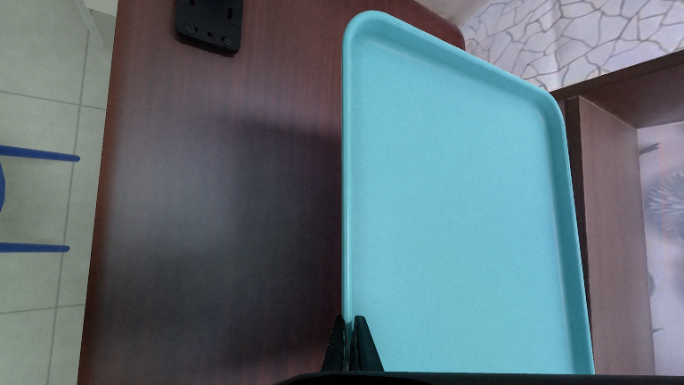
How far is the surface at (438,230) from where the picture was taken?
Around 15.8 cm.
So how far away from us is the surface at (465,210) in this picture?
Around 17.2 cm.
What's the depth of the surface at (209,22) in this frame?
Around 31.6 cm.
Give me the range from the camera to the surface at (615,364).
Around 28.0 cm.
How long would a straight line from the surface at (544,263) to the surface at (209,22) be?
Around 41.9 cm.
